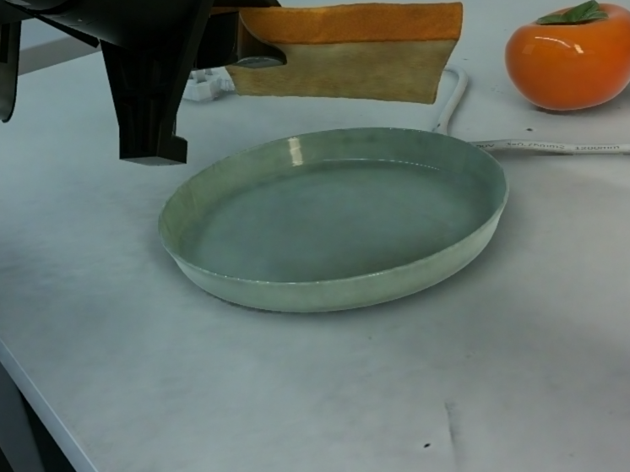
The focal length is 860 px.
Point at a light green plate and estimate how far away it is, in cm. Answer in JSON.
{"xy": [315, 228], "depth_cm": 45.8}
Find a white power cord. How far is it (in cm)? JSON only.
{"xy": [572, 148], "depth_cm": 49.4}
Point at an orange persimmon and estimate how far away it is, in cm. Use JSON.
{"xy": [583, 42], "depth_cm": 52.1}
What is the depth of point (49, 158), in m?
0.646
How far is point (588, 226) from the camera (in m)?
0.421
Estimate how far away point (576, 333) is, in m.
0.346
